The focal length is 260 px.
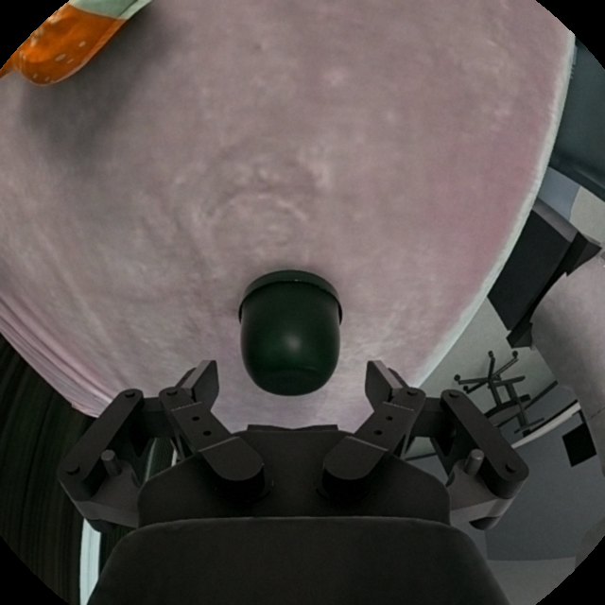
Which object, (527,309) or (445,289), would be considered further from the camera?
(527,309)

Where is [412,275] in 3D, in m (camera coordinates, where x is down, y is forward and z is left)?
(-0.021, 0.196, -0.088)

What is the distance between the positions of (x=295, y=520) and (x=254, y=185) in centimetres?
15.6

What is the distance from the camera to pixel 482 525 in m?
0.047

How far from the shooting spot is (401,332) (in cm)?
24.8

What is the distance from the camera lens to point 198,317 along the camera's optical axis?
224 mm

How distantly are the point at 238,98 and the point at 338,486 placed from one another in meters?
0.165

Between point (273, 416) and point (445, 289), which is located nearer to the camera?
point (445, 289)

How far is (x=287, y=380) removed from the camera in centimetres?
16.5

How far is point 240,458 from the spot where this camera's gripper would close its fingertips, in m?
0.095

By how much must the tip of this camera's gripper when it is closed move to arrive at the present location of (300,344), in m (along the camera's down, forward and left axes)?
(-0.016, 0.004, -0.005)

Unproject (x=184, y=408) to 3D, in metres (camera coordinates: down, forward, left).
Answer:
(0.036, 0.078, 0.040)

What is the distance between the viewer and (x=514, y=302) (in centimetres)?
25.2

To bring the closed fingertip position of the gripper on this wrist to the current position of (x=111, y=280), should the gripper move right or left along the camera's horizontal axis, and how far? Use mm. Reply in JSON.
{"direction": "left", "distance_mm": 162}

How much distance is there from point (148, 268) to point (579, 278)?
412mm

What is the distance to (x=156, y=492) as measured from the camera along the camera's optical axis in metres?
0.046

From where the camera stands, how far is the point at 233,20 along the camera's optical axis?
0.239ft

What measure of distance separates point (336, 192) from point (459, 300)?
0.523 feet

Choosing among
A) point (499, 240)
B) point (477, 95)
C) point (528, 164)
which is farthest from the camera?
point (499, 240)

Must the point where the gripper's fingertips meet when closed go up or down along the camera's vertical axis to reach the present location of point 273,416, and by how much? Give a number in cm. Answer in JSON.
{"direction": "down", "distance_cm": 14.2}

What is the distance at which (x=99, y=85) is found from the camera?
8.3 centimetres

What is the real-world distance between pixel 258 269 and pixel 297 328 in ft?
0.192

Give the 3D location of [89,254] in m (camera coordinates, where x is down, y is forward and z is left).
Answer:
(-0.040, 0.167, 0.178)

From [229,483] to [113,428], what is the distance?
5.1cm

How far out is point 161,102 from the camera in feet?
0.331

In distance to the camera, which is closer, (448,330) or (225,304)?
(225,304)

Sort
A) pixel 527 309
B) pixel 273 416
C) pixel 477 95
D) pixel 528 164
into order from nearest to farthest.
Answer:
pixel 477 95, pixel 528 164, pixel 527 309, pixel 273 416
